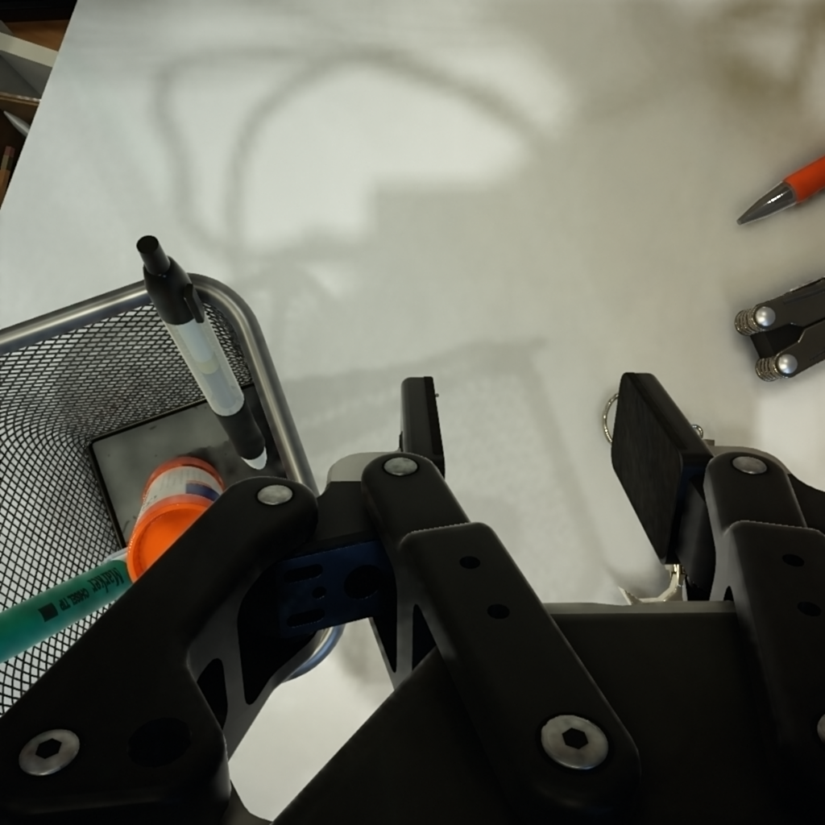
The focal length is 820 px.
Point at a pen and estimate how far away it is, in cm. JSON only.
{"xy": [173, 298], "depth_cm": 18.6}
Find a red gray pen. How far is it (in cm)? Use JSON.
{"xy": [807, 175], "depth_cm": 30.2}
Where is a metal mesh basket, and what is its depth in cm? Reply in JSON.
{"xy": [149, 446], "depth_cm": 30.1}
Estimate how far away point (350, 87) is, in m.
0.310
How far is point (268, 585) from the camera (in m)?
0.117
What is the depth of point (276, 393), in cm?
19.6
